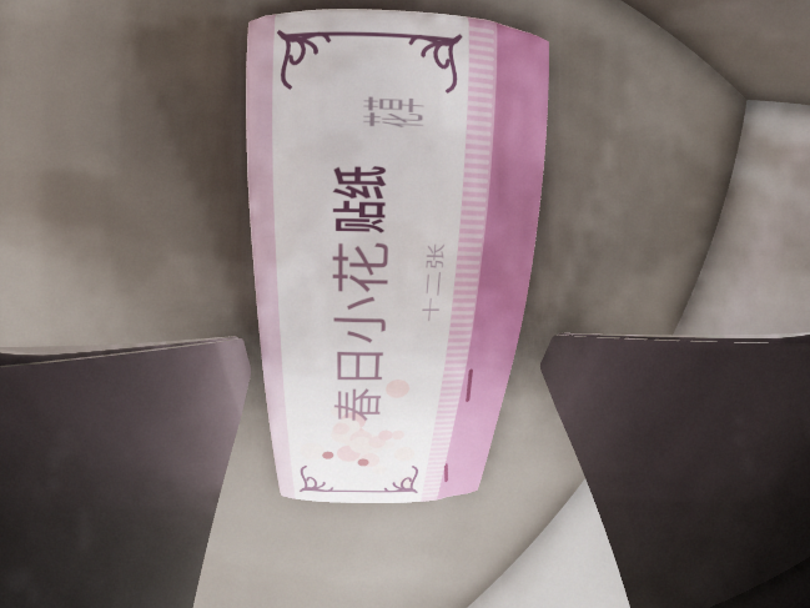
Is the surface at column 99, row 216 found on the right side of the jaws from the camera's view?
(A) No
(B) Yes
Answer: A
hand lined up w/ the surface at column 418, row 134 to within 2 cm?
(A) No
(B) Yes
Answer: A
What's the approach-axis offset to the pink white packet located at column 452, row 145 from the fingertips?
Answer: 1.5 cm
How far should you strafe to line up with the pink white packet located at column 452, row 145?
Answer: Right 0.8 cm
Is the robot's tool lined up with the surface at column 498, row 59, allowing 4 cm of error?
(A) No
(B) Yes
Answer: A
Depth of the surface at column 498, row 59 from the viewer?
(A) 4.7 cm
(B) 3.2 cm
(C) 6.8 cm
(D) 2.2 cm
Answer: C
